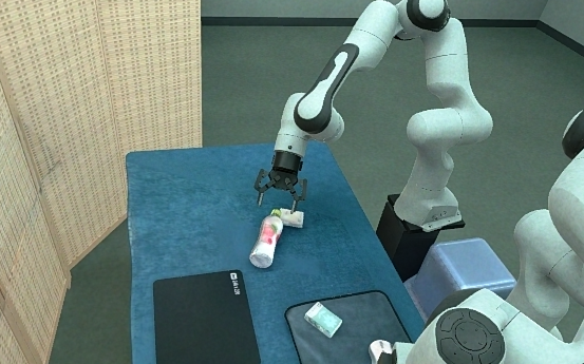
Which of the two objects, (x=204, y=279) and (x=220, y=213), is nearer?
(x=204, y=279)

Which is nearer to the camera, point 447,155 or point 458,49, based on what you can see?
point 458,49

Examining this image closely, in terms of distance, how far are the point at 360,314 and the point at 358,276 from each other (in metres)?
0.13

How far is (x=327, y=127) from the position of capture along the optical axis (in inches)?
46.49

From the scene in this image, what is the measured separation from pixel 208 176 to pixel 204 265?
39.2 centimetres

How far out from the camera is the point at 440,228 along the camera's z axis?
1.48 m

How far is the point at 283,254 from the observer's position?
132.1 centimetres

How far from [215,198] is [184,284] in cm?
35.5

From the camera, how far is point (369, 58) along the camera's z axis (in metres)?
1.21

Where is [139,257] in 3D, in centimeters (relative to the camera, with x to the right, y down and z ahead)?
(-42.5, 21.2, 124.7)

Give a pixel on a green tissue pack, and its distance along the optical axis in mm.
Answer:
(325, 326), 1124 mm

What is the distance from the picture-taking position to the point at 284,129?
1.27 meters

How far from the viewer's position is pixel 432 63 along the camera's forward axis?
127.3 centimetres

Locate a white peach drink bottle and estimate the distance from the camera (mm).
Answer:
(265, 235), 1289 mm

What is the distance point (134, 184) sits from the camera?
4.850 ft

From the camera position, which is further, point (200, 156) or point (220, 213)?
point (200, 156)

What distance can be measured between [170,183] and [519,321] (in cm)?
119.2

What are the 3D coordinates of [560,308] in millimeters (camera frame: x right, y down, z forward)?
(577, 273, 989)

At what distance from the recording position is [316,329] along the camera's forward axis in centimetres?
113.4
